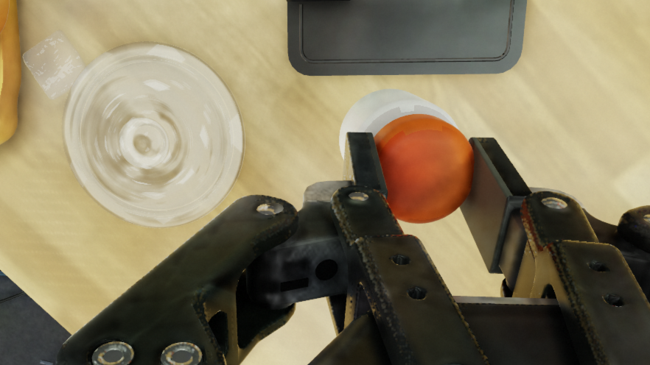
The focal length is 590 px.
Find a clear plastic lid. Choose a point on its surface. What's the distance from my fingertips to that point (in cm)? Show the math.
Where the fingertips would meet: pixel (415, 166), depth ~ 17.0 cm
Clear plastic lid: pixel (120, 130), depth ~ 31.0 cm
Ahead = object depth - fingertip depth = 31.0 - 17.0 = 14.0 cm
Right of the fingertips ~ -12.4 cm
Down from the fingertips ~ -3.5 cm
Straight-line distance = sqrt(ahead**2 + right**2 + down**2) = sqrt(14.0**2 + (-12.4)**2 + (-3.5)**2) = 19.0 cm
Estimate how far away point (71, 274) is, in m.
0.35
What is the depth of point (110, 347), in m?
0.09
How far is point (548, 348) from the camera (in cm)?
9.0
